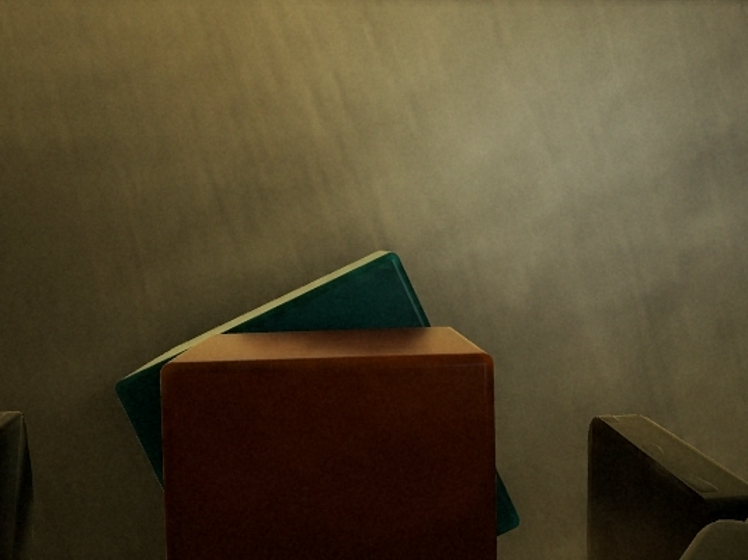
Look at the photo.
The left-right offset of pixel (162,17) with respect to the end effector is 35 mm to the left.
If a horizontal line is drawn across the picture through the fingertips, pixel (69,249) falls above it.
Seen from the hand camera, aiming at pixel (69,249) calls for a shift up.
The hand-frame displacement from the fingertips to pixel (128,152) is 42 mm to the left, 49 mm up and 72 mm forward.
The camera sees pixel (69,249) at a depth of 194 mm.
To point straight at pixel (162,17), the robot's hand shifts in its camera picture up.
